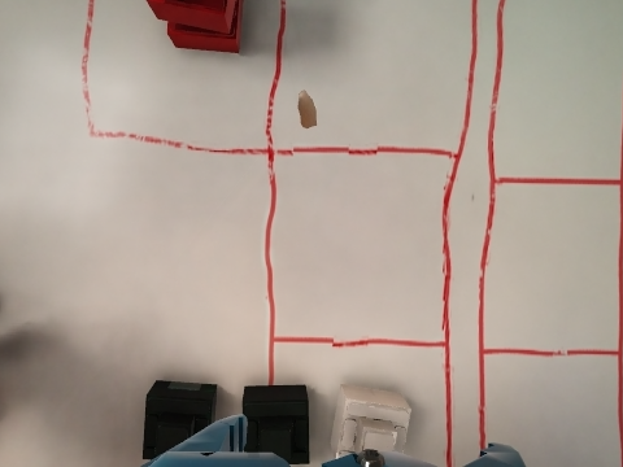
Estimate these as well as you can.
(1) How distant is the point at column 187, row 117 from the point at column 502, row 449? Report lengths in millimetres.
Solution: 192
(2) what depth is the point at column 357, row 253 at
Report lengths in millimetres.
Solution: 242
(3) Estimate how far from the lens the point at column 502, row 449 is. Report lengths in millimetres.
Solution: 135
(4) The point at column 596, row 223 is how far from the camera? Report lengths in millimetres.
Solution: 251
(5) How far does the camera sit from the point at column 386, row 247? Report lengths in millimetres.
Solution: 243
